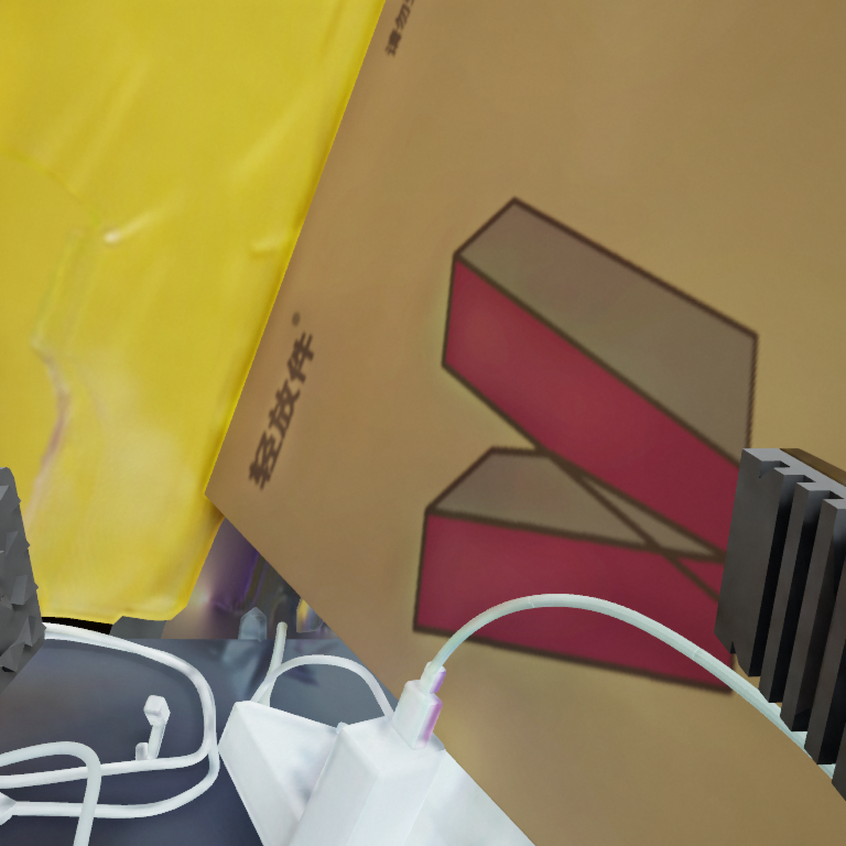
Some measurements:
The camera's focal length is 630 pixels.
Prompt: Using the camera on the wrist, should the hand be nudged up or down to point right at the white cable at (622, 614)?
A) down
B) up
Response: A

Prompt: To aim straight at the white charger plug at (381, 752), how far up or down in the tool frame should the gripper travel?
A) 128 mm up
B) 128 mm down
Response: B

Prompt: What depth would a depth sensor at the camera report for the white charger plug at (381, 752)?
A) 401 mm
B) 206 mm
Response: B

Prompt: which way to nudge the arm for the white block at (294, 759), left or right
A) left
B) right
Response: A

Prompt: Work out how far the gripper fingertips are from the spot at (495, 325).
A) 183 mm
B) 87 mm
C) 388 mm
Response: A

Prompt: how much do we shift the wrist sideways to center the fingers on the white cable at (622, 614)
A) 60 mm left
B) 60 mm right
Response: B

Prompt: Which side of the fingers is the white charger plug at (381, 752) on, and how far over, in mm?
Response: 7 mm left

